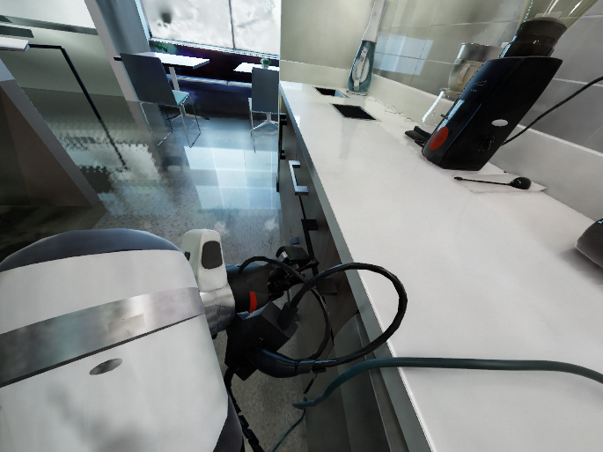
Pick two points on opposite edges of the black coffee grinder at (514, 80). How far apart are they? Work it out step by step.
True size: about 14.2 cm
Endpoints: (487, 60), (538, 98)
Size in the image = sqrt((538 - 487)^2 + (98 - 60)^2) = 64 px
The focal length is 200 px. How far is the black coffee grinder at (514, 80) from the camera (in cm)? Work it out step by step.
Distance from the camera = focal length * true size / size in the image = 200 * 14.2 / 64 = 44.4 cm
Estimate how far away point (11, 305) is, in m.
0.086
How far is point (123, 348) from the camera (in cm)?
9.4
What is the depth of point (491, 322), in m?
0.234
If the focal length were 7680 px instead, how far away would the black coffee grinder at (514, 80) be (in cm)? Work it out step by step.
Distance from the camera = focal length * true size / size in the image = 7680 * 14.2 / 64 = 1704.0 cm
